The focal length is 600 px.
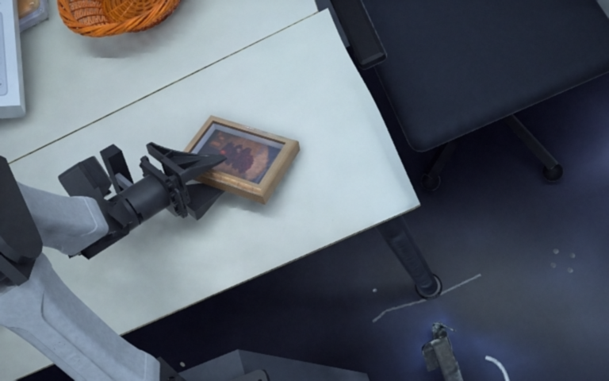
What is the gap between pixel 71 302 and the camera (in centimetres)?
61.2

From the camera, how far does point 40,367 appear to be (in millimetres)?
1002

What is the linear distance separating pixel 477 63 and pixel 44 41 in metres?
0.906

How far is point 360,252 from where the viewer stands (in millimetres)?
1700

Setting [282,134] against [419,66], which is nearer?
[282,134]

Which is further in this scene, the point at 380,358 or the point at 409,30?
the point at 380,358

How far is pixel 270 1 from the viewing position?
1101 millimetres

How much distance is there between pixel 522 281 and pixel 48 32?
1.262 m

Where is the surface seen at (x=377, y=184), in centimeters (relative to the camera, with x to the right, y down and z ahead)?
(11.2, -0.9, 92.9)

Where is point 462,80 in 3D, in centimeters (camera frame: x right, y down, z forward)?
(33.7, -23.4, 128.2)

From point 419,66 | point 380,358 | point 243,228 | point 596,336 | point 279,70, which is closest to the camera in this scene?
point 243,228

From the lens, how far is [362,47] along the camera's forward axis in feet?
3.706

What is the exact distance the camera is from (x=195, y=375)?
0.805 metres

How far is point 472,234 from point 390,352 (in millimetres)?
385

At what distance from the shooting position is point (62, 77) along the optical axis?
3.914 feet

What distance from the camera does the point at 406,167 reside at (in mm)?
1739

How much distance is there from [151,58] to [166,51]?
3.1cm

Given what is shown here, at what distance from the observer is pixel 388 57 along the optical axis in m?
1.352

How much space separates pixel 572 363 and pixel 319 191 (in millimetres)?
906

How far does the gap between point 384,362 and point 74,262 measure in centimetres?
87.9

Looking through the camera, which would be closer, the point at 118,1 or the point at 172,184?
the point at 172,184

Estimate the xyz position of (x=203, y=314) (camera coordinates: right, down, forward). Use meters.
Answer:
(-0.299, 0.367, 1.780)

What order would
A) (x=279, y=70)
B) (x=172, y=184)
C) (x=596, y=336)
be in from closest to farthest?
1. (x=172, y=184)
2. (x=279, y=70)
3. (x=596, y=336)
